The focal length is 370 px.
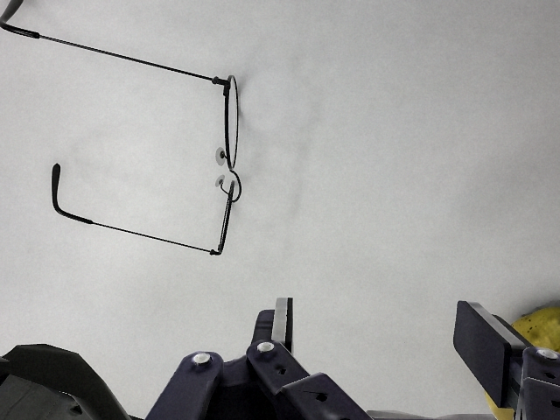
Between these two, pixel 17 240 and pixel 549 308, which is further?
pixel 17 240

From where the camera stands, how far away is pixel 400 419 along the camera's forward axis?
0.087 metres

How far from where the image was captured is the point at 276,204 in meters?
0.257

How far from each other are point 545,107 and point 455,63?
1.93 inches

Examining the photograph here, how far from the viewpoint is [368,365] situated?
372 millimetres

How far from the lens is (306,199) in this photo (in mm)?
248

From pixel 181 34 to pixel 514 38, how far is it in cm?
15.7

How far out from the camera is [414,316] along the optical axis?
30.5cm

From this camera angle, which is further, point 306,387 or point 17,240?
point 17,240

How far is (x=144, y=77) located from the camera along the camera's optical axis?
0.704ft

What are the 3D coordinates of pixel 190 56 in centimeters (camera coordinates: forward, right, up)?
(20.0, -4.8, 8.2)

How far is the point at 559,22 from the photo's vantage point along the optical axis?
0.510 feet

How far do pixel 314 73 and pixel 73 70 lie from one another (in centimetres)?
14.4

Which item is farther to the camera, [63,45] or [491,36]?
[63,45]

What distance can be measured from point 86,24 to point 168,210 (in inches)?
5.20

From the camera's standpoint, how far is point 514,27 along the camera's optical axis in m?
0.160

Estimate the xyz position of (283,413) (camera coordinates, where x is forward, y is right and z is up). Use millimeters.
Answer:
(89, 1, -49)
